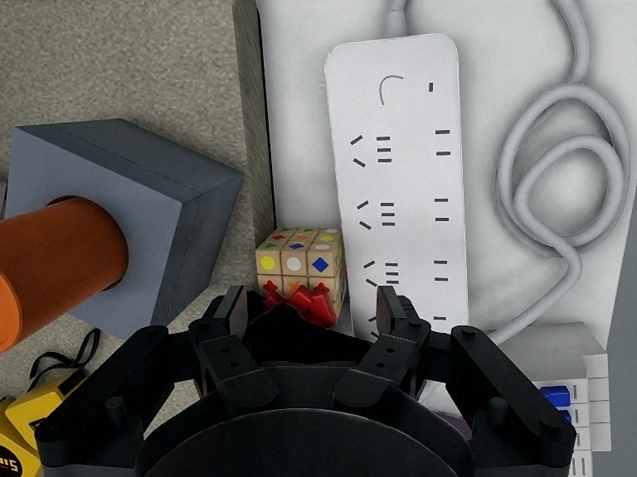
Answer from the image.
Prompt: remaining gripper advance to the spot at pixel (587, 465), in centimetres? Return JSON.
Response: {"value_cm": 2.8}

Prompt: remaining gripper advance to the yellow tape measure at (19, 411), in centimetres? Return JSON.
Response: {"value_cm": 9.9}

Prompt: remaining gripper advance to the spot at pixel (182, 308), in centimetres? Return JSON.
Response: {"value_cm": 5.6}

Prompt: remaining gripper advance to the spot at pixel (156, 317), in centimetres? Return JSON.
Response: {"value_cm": 1.9}

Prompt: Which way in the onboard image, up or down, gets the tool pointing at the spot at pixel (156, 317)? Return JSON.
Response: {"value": "down"}

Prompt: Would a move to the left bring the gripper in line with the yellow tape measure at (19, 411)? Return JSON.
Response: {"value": true}

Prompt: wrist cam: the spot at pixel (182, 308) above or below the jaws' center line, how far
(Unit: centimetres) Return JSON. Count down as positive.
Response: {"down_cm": 2.9}

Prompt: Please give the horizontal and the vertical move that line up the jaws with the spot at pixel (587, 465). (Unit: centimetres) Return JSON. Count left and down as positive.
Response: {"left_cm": -17.6, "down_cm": 12.7}

